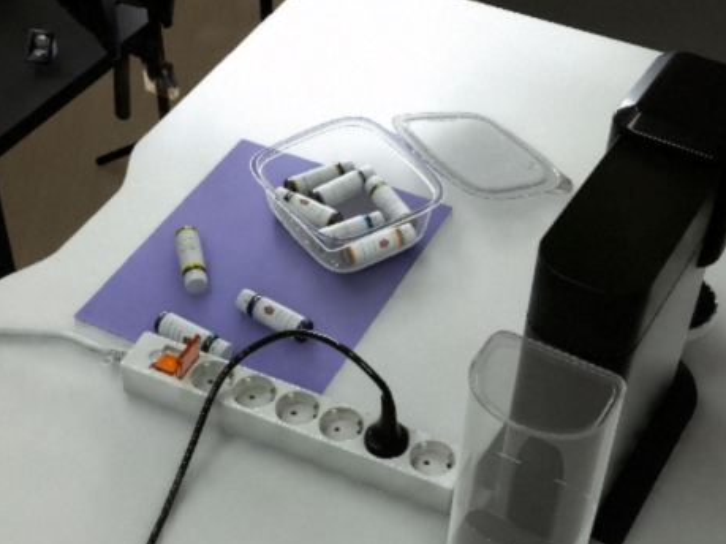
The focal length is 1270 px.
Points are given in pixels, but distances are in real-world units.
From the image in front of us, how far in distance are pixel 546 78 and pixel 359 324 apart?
482mm

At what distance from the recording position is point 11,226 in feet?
7.983

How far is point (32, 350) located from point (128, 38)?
51.0 cm

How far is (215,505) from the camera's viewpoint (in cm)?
106.6

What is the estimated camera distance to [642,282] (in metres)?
0.851

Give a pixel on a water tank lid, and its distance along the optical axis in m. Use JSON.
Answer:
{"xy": [519, 366], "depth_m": 0.877}

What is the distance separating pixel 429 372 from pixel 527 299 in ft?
0.467

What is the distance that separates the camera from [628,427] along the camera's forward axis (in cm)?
102.1

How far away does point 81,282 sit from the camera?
126.0 centimetres

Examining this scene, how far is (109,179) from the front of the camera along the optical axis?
2.547 m

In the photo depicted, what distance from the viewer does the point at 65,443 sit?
1.109m

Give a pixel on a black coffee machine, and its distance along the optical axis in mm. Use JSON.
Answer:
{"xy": [684, 139], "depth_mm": 946}

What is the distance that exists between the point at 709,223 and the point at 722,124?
0.076 meters

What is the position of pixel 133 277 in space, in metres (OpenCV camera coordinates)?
(-0.229, 0.005, 1.265)

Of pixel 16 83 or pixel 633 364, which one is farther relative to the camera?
pixel 16 83

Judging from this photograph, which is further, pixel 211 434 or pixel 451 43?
pixel 451 43

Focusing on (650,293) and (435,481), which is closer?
(650,293)

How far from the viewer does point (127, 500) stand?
1066mm

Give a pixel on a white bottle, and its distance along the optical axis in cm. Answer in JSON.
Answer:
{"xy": [187, 263], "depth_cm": 125.0}

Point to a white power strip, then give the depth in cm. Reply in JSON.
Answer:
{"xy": [421, 478], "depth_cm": 104.5}

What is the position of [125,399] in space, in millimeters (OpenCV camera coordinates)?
(-216, 116, 1149)
